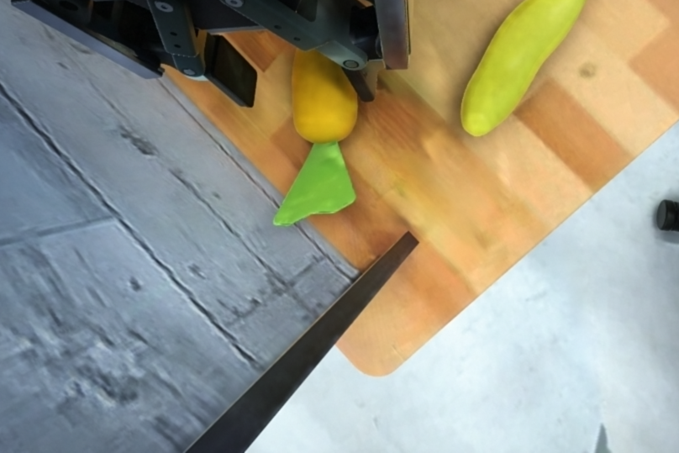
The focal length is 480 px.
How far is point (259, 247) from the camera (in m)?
0.260
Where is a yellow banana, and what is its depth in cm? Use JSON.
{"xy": [492, 92], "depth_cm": 24.0}
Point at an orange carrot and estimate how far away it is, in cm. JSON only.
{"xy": [329, 178], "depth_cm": 26.3}
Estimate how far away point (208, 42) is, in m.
0.222
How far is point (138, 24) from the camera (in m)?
0.213
